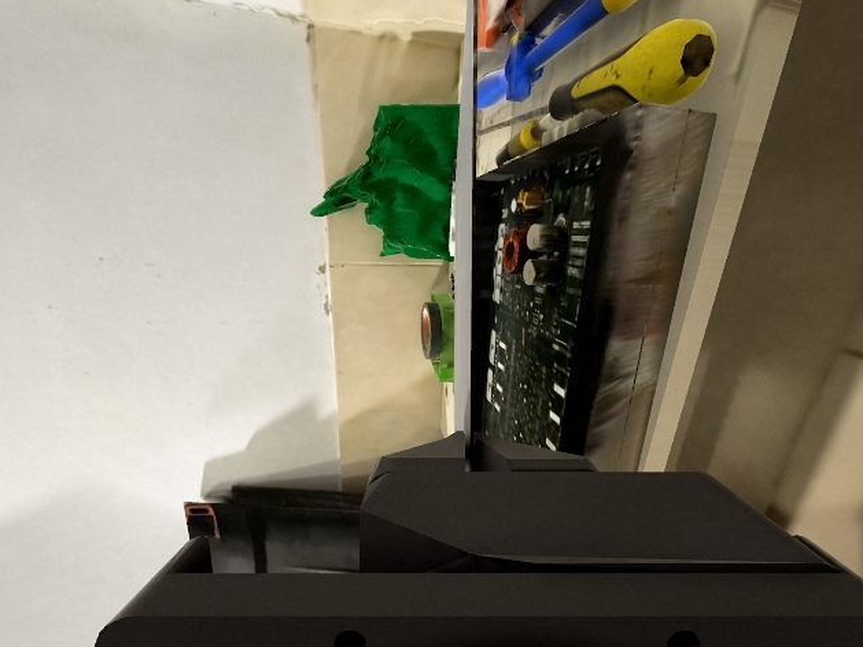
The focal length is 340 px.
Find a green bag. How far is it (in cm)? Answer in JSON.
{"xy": [415, 222], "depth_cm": 56.9}
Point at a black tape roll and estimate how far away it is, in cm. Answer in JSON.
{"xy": [432, 324], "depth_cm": 58.3}
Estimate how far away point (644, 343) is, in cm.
18.0
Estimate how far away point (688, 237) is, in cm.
16.8
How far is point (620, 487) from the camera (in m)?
0.064
